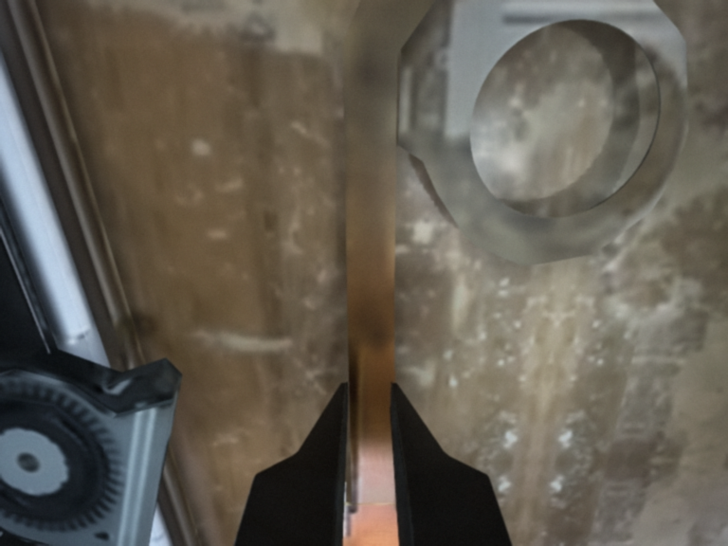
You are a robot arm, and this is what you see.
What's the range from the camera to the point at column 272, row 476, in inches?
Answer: 2.5 inches.
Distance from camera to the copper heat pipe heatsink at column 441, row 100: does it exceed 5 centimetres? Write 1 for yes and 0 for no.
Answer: 1
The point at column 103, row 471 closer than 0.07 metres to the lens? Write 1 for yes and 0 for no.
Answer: 0
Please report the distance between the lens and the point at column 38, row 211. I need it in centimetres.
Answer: 8.3 centimetres.
